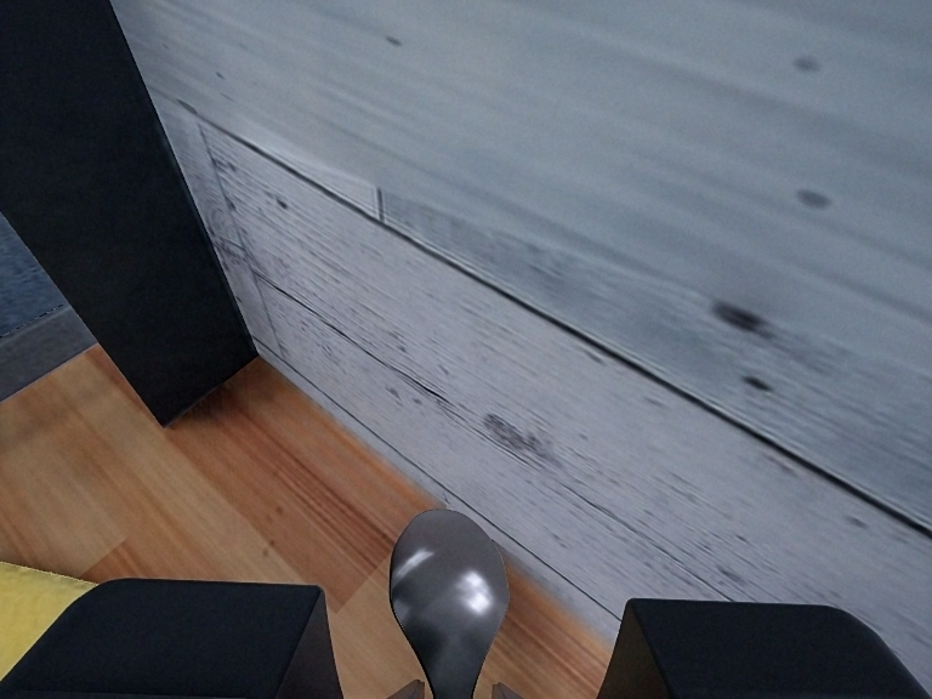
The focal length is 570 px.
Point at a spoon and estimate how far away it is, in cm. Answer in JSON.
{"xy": [445, 624], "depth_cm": 14.1}
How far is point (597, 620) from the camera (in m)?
0.183
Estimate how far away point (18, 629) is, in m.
0.170
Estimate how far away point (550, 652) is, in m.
0.177
